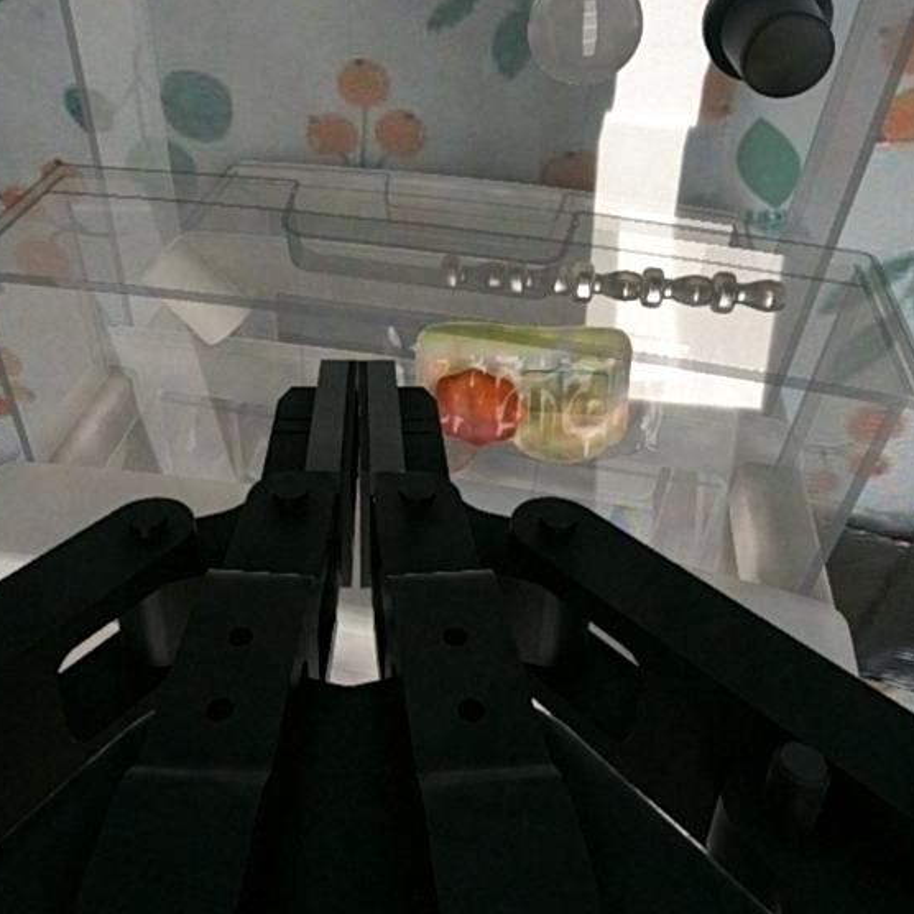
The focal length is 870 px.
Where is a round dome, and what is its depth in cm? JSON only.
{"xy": [571, 35], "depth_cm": 23.5}
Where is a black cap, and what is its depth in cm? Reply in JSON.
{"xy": [773, 18], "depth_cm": 20.4}
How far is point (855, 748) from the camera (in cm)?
8.4
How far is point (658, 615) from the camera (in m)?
0.10
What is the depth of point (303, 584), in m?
0.10
